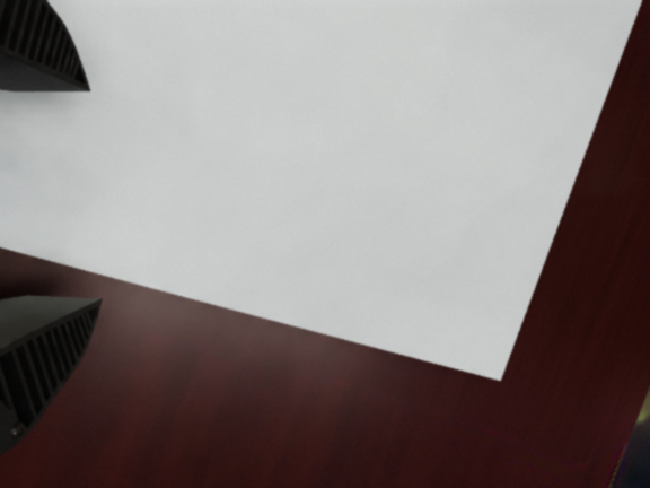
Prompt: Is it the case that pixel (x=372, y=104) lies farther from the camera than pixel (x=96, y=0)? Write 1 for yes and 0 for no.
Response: 1

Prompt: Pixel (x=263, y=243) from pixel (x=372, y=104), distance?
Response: About 0.069 meters

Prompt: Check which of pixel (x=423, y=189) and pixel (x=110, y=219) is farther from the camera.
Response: Pixel (x=423, y=189)

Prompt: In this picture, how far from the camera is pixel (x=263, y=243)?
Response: About 0.226 meters

